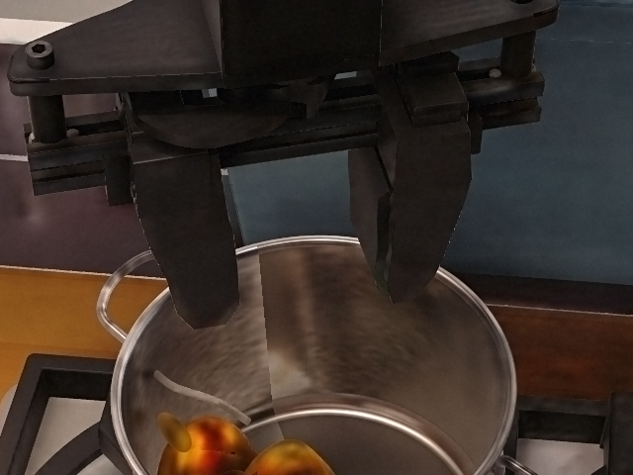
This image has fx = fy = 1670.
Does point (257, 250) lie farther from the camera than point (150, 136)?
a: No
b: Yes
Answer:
b: Yes
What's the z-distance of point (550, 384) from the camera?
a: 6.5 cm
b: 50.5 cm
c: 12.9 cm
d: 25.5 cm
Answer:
b: 50.5 cm
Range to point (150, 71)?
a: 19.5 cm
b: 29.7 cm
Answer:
b: 29.7 cm
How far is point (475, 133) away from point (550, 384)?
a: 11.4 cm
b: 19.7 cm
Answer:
b: 19.7 cm
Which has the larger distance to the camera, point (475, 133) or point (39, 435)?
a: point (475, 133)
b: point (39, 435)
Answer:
b: point (39, 435)
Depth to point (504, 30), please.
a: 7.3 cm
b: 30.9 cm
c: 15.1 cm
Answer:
b: 30.9 cm
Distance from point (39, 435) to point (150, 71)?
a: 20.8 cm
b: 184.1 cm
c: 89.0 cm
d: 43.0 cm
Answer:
a: 20.8 cm
